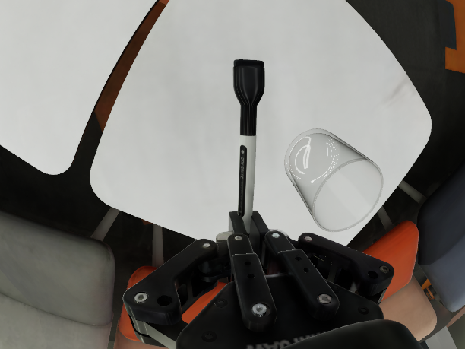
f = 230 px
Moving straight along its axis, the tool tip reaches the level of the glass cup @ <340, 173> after 81mm.
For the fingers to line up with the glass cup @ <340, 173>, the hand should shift 139mm right.
